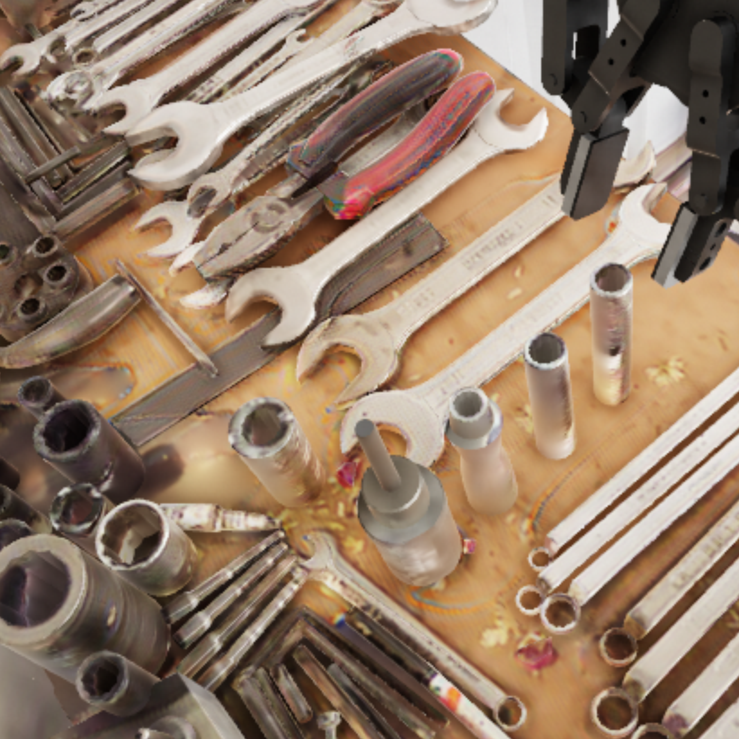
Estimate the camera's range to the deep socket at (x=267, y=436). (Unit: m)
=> 0.486 m
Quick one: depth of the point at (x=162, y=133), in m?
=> 0.635 m
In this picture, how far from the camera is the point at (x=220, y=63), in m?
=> 0.674 m
